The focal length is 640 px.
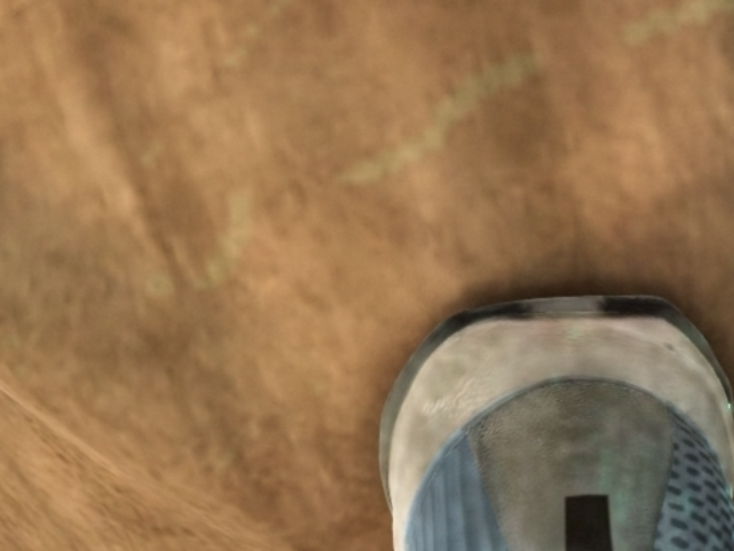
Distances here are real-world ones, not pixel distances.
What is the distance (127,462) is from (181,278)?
0.051 m

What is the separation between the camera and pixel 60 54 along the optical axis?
0.131 metres

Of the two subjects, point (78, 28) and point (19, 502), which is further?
point (19, 502)

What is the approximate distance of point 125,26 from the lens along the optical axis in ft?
0.420

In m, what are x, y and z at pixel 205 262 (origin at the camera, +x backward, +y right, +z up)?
(-0.147, -0.038, 0.004)

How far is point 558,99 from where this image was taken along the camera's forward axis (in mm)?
120

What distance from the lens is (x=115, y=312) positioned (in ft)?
0.484

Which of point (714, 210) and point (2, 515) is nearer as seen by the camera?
point (714, 210)

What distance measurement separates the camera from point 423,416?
0.399 feet

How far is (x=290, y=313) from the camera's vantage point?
0.488 ft

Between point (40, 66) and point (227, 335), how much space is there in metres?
0.079

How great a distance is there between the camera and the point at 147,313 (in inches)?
5.86

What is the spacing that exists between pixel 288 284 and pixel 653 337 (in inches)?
3.16

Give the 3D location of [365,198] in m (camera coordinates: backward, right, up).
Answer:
(-0.135, 0.000, 0.016)

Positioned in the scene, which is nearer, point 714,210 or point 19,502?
point 714,210

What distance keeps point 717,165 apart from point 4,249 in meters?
0.163

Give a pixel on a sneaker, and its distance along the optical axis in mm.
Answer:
[563, 425], 95 mm

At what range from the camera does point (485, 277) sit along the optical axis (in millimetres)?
138
